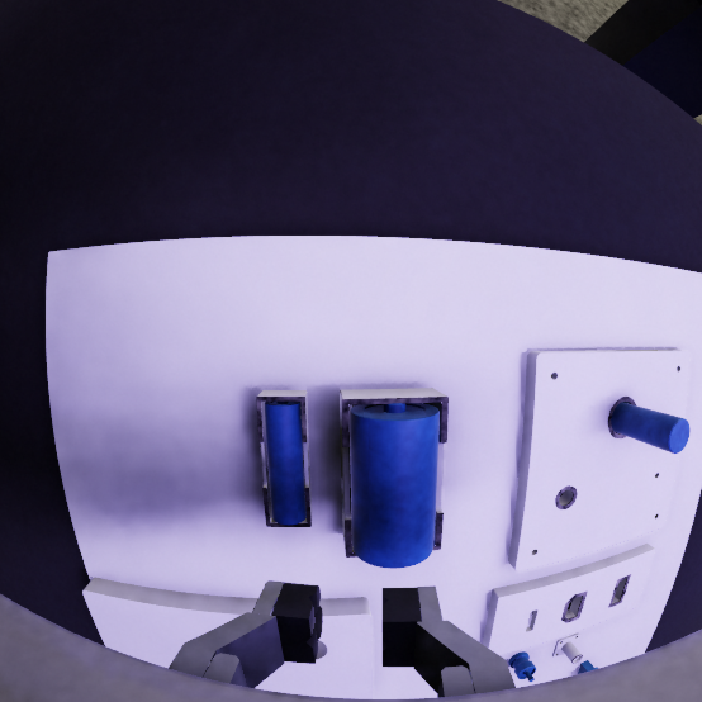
<question>Distance of the thick blue battery at (x=401, y=459) from camera < 6 cm?</question>
<answer>No</answer>
<question>how far away is the blue rod at (x=636, y=425) from point (x=640, y=174)
Use cm. Roughly is fine.</question>
<answer>~15 cm</answer>
<question>Taking depth into account, what's the distance between the thick blue battery at (x=401, y=459) and point (x=102, y=199), in cm? Roughly is fine.</question>
<answer>Around 18 cm, point to point.</answer>
<question>Measure point (x=13, y=498) to point (x=440, y=197), straight line. Use cm. Roughly is fine.</question>
<answer>Just about 28 cm.</answer>
<question>How distant is point (x=199, y=164) from point (x=108, y=641), in cm? Roughly is fine.</question>
<answer>It comes to 25 cm.</answer>
<question>Less than 8.5 cm from the camera: is that where the blue rod at (x=636, y=425) is?</question>
<answer>No</answer>
<question>please estimate depth for point (x=199, y=164)
Use cm. Roughly is fine.</question>
<answer>Estimated at 15 cm.</answer>
<question>what is distance of point (x=640, y=174) to the camera
Use cm. Roughly is fine.</question>
<answer>The depth is 17 cm.</answer>
